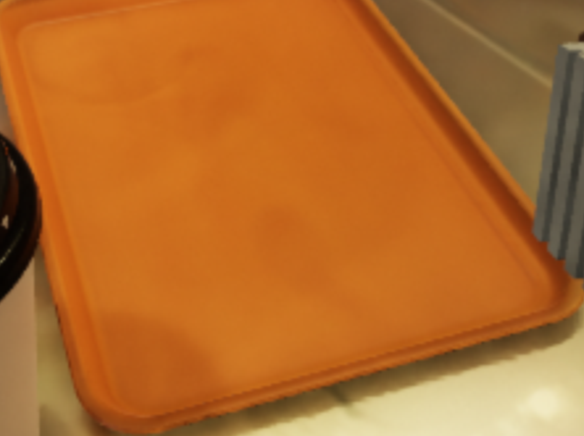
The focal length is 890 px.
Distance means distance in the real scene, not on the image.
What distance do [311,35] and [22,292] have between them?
0.323 meters

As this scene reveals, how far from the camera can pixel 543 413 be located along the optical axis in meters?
0.368

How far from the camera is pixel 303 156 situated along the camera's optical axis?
456 mm

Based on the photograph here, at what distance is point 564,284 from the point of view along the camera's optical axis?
397mm

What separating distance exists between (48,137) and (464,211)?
21.2cm

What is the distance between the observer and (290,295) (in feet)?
1.293

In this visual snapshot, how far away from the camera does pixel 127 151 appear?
1.470 ft

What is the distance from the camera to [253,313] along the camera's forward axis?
0.386m

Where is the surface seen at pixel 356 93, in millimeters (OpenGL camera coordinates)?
(35, 69, -493)

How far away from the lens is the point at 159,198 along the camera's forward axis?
1.402 feet

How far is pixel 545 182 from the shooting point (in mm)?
99

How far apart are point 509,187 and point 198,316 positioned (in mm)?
160

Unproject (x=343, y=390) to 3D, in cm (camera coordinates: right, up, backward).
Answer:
(2.0, -6.9, -36.7)
